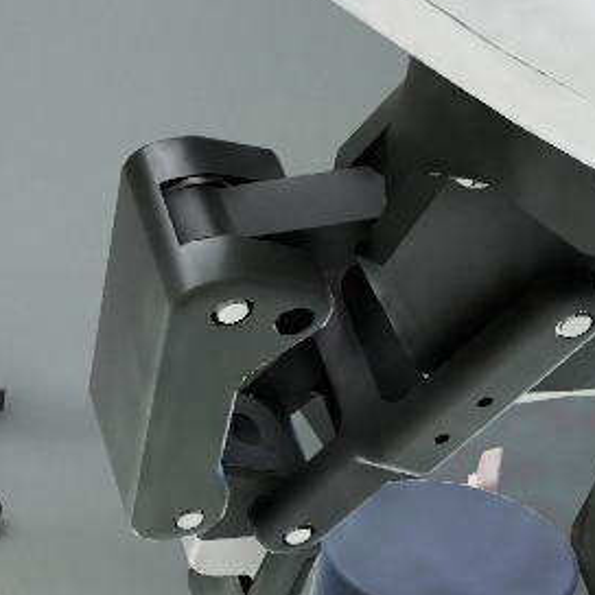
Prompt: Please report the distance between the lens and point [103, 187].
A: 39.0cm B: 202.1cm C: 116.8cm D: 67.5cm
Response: C

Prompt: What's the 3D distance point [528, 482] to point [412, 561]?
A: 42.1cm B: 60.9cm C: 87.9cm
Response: A

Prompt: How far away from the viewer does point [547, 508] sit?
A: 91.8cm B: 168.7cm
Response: A

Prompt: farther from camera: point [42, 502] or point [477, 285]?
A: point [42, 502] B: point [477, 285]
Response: A

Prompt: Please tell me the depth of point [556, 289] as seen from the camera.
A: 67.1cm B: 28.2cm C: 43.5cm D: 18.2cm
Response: C

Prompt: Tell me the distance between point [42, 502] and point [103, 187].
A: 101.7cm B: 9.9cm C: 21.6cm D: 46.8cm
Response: C

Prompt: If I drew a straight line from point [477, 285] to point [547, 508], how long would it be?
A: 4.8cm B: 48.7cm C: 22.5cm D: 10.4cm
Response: B

